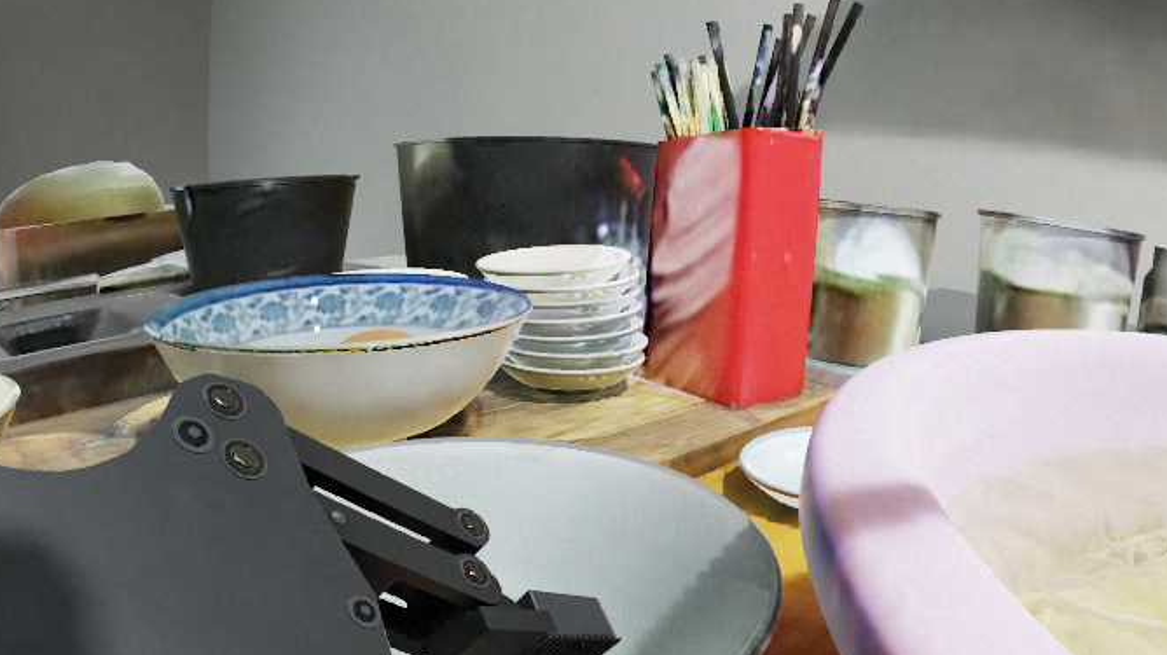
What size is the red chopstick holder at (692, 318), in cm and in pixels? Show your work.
Actual size: about 16.5 cm
Edge pixels: (719, 403), (742, 129)
Size in the image = sqrt((742 - 719)^2 + (403 - 129)^2) = 275 px
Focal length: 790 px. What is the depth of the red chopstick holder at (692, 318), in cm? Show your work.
Distance = focal length * actual size / size in the image = 790 * 16.5 / 275 = 47.4 cm
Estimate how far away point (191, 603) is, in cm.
7.5
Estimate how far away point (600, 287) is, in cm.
44.8
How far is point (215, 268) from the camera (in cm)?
66.5
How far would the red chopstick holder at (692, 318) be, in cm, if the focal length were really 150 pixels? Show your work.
Distance = focal length * actual size / size in the image = 150 * 16.5 / 275 = 9.0 cm
